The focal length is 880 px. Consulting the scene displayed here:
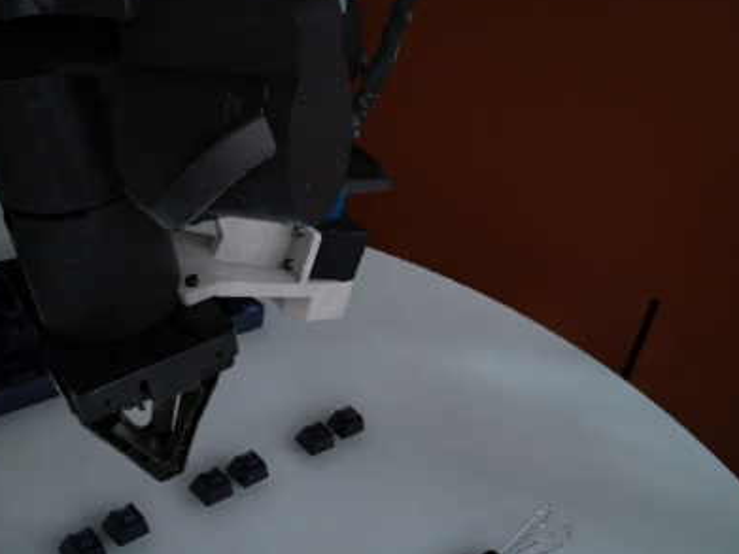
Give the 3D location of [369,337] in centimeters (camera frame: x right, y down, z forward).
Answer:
(0.0, 4.4, 63.6)

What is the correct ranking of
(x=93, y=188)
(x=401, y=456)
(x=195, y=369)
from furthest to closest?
(x=401, y=456)
(x=195, y=369)
(x=93, y=188)

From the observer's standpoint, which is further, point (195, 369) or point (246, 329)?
point (246, 329)

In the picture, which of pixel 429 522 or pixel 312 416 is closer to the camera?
pixel 429 522

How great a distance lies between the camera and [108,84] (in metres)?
0.27

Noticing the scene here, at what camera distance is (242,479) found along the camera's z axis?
467mm

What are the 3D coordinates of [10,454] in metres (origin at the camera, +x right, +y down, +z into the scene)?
(-0.192, 0.095, 0.466)

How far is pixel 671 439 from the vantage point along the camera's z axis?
594 mm

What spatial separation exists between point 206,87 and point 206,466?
0.28 m

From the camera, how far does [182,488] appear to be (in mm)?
467

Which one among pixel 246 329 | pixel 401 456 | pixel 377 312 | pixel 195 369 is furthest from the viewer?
pixel 377 312

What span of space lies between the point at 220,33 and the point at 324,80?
0.113ft

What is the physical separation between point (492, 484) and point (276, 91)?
0.33 meters

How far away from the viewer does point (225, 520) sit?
453mm

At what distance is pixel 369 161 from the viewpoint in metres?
0.88

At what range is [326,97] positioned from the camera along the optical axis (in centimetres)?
27.7

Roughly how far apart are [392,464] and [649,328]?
1.21 metres

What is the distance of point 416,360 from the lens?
0.62 m

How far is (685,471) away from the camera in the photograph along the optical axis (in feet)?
1.85

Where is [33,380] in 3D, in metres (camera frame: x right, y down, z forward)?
(-0.189, 0.059, 0.493)

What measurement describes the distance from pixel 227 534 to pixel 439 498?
125 mm

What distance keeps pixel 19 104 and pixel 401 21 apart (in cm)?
16.5

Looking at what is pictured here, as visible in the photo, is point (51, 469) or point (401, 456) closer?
point (51, 469)
